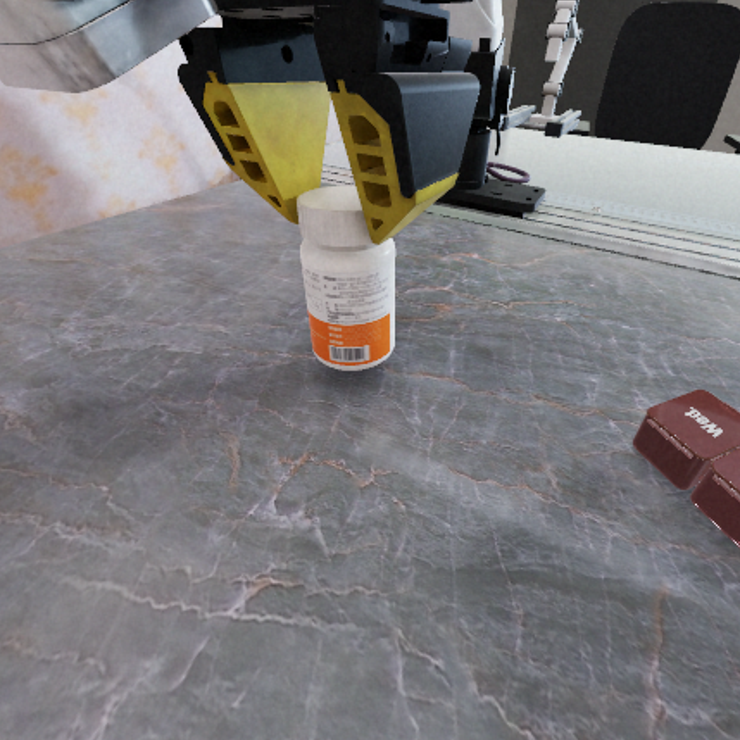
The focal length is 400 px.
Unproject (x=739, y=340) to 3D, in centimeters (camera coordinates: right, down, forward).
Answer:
(23.8, -2.0, 23.2)

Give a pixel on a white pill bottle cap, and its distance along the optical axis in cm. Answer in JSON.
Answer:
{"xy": [337, 207], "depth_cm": 15.7}

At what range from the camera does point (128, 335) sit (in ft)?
0.839

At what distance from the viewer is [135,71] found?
0.423m

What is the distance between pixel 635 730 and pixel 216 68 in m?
0.233

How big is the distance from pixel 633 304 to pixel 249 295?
0.274 m

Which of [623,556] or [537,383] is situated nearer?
[623,556]

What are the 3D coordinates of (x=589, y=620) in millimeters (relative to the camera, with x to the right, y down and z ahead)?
(71, 77, 133)

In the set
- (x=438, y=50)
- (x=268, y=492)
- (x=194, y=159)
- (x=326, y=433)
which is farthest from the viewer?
(x=194, y=159)

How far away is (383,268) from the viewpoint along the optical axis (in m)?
0.175

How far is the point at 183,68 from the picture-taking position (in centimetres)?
13.9

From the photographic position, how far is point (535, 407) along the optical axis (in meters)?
0.199

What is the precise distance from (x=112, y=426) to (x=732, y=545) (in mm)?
258

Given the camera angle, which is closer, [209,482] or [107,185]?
[209,482]

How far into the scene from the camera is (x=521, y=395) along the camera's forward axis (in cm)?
20.6

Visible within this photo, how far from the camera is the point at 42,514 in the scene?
173mm

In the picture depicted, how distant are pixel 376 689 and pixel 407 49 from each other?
187 mm

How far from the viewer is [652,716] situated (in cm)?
11.6
